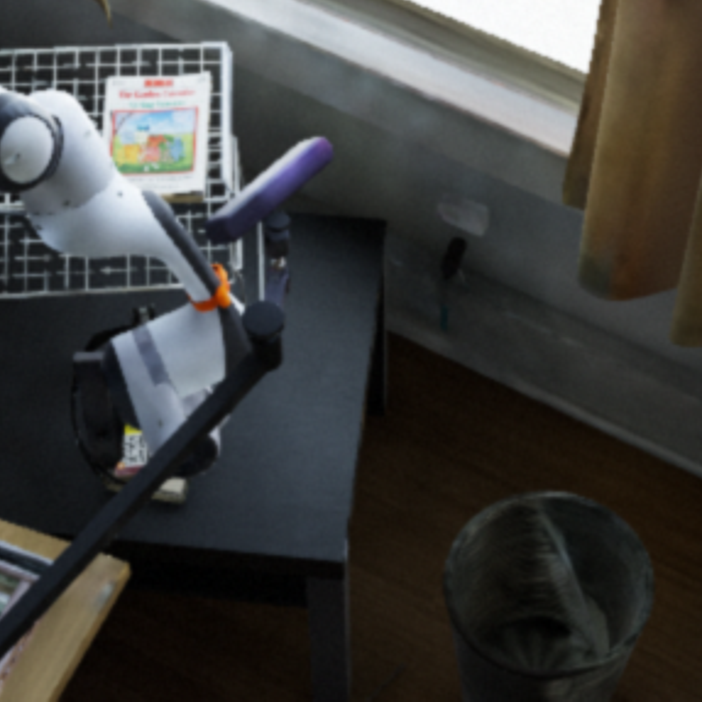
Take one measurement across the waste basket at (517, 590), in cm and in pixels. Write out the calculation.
True size ≈ 27.1 cm
Edges: (445, 596), (652, 596)
Apparent size = 652 - 445 = 207 px
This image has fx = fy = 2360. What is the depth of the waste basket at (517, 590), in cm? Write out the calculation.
Depth = focal length * true size / apparent size = 2360 * 27.1 / 207 = 309.0 cm
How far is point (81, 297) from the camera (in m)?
3.293
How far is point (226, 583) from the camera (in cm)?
328.6
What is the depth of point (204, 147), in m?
2.924
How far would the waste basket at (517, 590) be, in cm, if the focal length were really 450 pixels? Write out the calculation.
Depth = focal length * true size / apparent size = 450 * 27.1 / 207 = 58.9 cm
